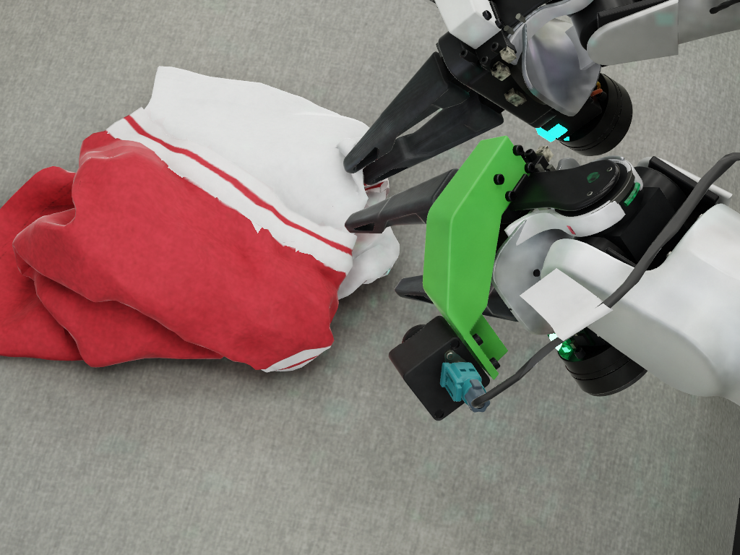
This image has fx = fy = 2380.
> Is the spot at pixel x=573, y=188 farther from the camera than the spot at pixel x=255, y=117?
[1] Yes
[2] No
[2] No
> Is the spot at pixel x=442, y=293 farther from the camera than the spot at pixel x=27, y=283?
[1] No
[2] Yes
[1] No
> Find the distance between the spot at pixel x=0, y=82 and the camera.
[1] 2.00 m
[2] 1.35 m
[2] 1.35 m
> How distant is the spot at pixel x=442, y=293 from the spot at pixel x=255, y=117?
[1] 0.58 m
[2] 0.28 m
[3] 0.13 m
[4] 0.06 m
[2] 0.28 m
